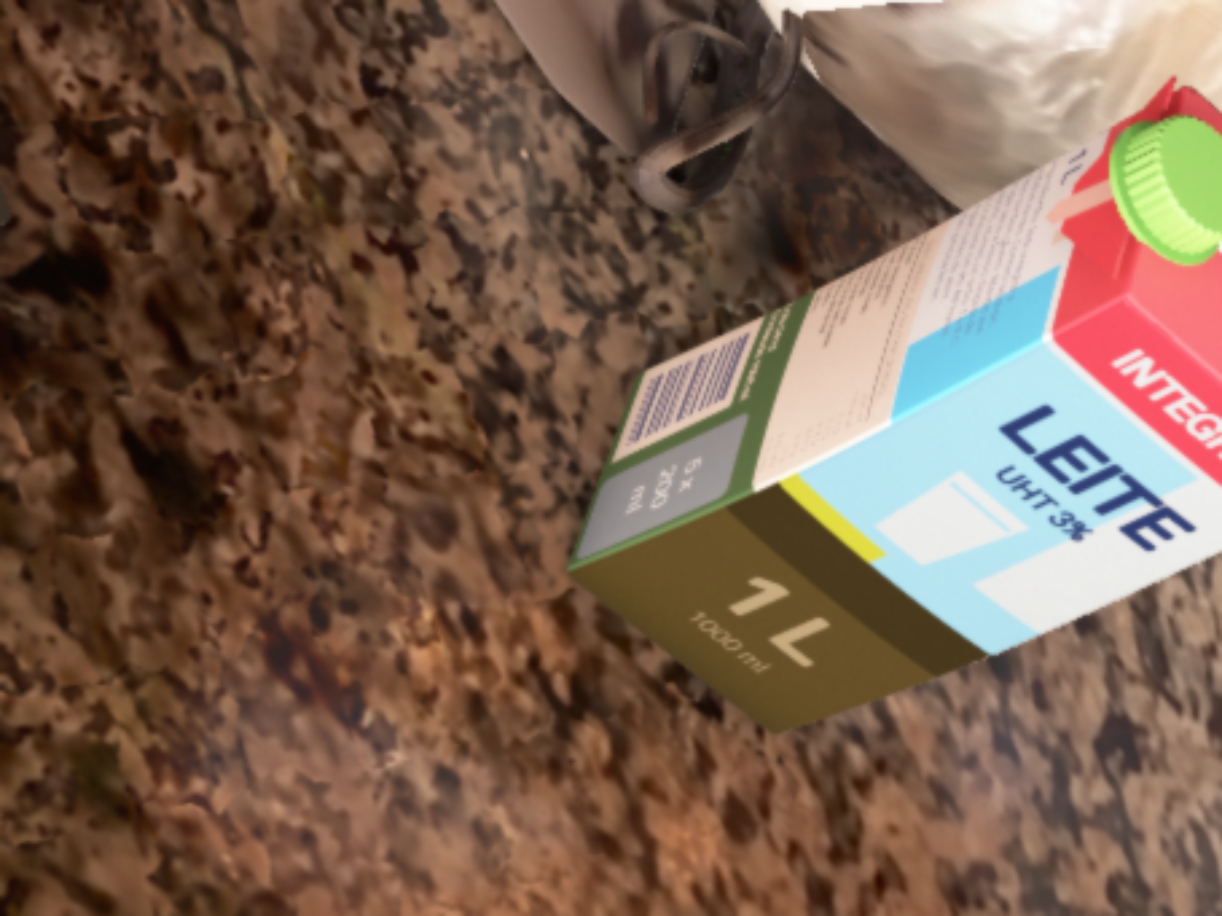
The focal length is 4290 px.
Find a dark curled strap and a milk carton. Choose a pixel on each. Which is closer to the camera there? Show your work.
Dark curled strap: pixel (729, 122), depth ≈ 118.2 cm
Milk carton: pixel (766, 458), depth ≈ 106.8 cm
Comparison: 106.8 < 118.2
Closer to the camera: milk carton
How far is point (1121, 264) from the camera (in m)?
0.986
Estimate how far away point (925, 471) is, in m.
1.038
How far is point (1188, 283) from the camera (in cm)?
99.2
